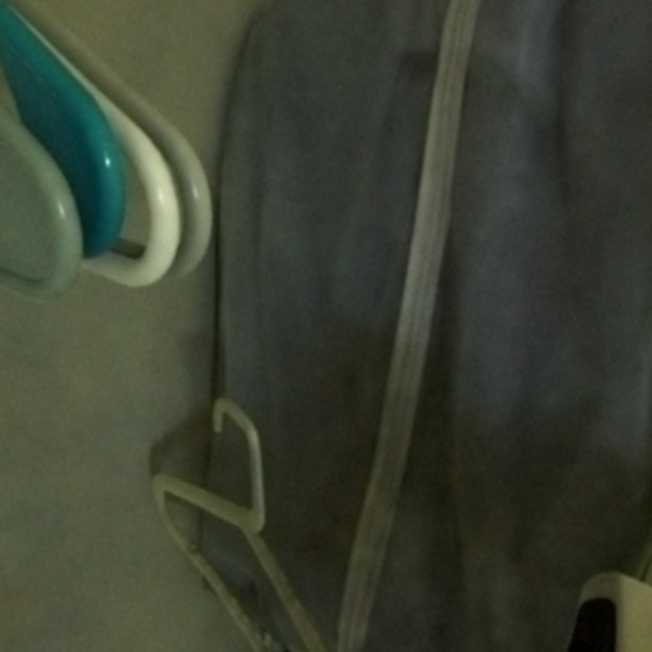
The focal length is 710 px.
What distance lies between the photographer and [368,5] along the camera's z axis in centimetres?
56.7

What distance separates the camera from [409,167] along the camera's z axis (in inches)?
22.01

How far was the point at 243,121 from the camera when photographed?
67.3 cm

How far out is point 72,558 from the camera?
0.735m

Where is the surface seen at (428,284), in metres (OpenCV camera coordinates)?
(0.082, -0.031, 0.574)

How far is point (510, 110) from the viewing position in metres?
0.490

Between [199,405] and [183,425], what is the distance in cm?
2.8

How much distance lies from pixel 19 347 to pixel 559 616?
49.7 cm

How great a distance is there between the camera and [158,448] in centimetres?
76.6

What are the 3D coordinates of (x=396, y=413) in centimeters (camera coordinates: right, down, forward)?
(6.1, 7.9, 62.2)

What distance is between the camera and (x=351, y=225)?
60.1 cm

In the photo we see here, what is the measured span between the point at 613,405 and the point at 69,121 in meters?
0.416

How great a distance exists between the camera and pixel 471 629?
1.892ft
